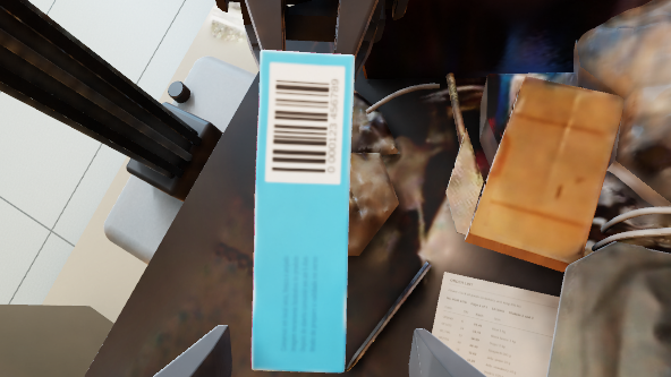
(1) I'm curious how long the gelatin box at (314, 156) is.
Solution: 8.7 centimetres
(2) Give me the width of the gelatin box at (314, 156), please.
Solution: 2.6 centimetres
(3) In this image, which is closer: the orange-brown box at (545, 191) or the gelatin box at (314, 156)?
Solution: The gelatin box
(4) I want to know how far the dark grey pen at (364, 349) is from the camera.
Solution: 49.2 centimetres
